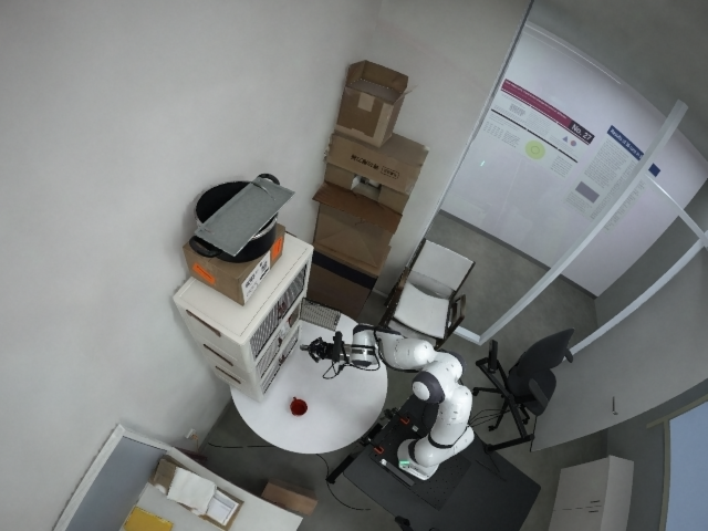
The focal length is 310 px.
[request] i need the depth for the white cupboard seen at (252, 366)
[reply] Estimated at 1.06 m.
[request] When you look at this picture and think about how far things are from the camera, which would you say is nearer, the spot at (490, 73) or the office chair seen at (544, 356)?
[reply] The spot at (490, 73) is nearer.
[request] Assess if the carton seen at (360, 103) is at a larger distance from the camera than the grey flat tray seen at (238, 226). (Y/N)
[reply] Y
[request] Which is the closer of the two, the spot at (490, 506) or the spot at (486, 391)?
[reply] The spot at (490, 506) sits closer.
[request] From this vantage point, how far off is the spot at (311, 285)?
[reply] About 2.62 m from the camera.
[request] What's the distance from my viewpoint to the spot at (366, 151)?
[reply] About 1.57 m.
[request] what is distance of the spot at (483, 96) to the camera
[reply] Looks like 1.41 m.
